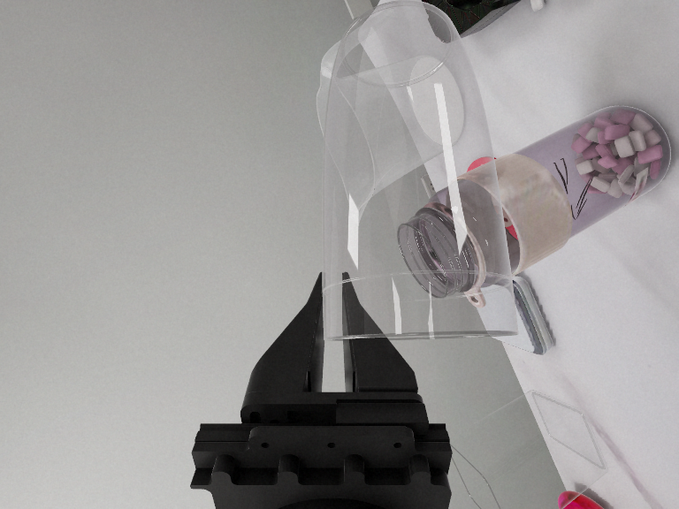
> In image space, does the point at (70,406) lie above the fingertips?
no
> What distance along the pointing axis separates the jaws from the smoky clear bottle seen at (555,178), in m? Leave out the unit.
0.082
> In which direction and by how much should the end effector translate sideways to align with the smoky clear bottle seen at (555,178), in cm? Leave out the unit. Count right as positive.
14.7
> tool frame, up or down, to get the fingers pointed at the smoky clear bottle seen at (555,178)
up
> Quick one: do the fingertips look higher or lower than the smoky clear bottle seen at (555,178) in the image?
lower
